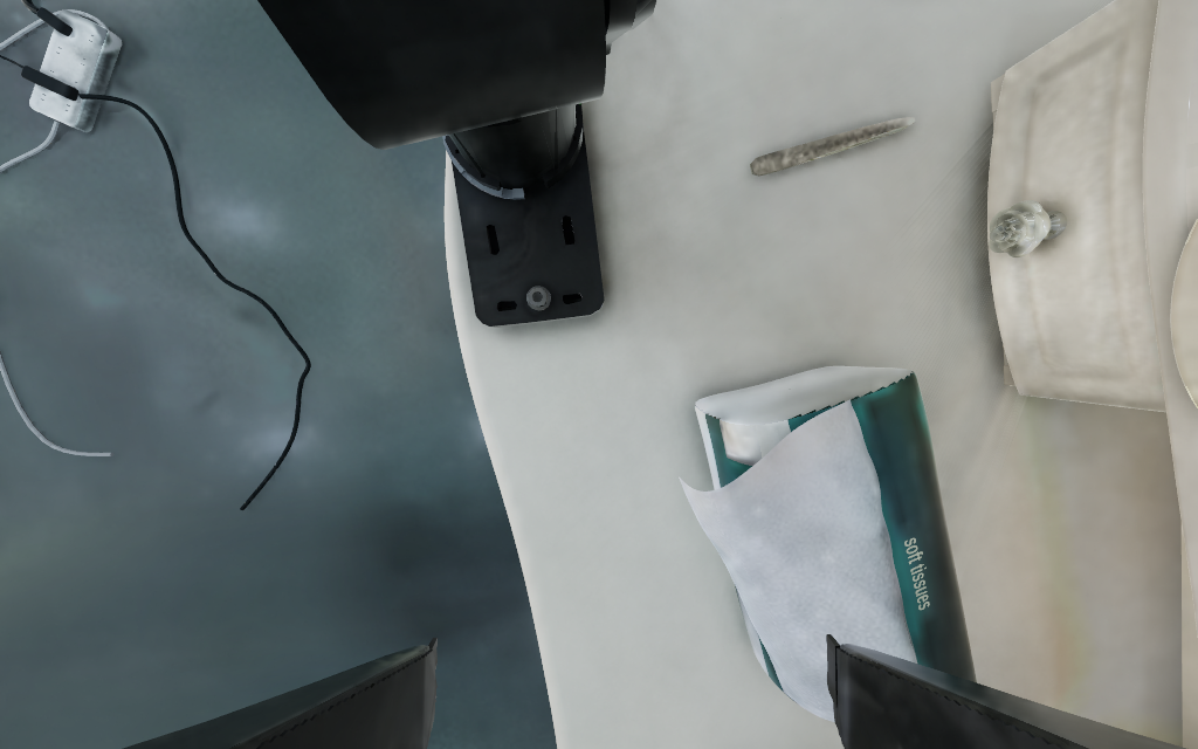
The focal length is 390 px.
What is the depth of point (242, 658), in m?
1.015
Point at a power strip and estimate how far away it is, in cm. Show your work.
Pixel: (76, 73)
Edge pixels: (48, 116), (83, 17)
Size in the image = √((83 - 48)² + (116 - 17)²) = 105 px
True size ≈ 23.1 cm
Distance from the camera = focal length · true size / size in the image = 390 · 23.1 / 105 = 85.8 cm
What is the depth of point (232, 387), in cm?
95.8
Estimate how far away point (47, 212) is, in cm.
91.1
